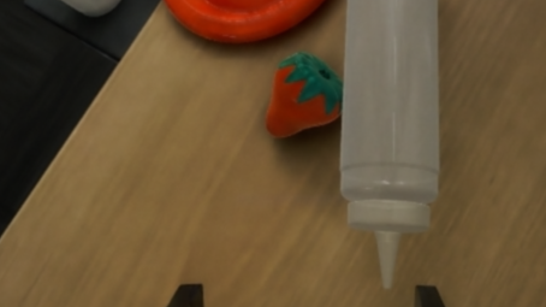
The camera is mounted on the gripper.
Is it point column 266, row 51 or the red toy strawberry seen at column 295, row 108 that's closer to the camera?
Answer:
The red toy strawberry seen at column 295, row 108.
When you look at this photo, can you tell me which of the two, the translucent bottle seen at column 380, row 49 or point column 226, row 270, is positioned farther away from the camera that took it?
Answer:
Point column 226, row 270.
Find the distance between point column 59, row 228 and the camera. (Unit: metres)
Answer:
About 0.340 metres.
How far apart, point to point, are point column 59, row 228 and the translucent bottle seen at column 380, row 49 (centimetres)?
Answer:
About 23.3 centimetres.
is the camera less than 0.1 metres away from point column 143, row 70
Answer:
No.
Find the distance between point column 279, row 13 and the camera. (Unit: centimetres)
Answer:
About 31.3 centimetres.
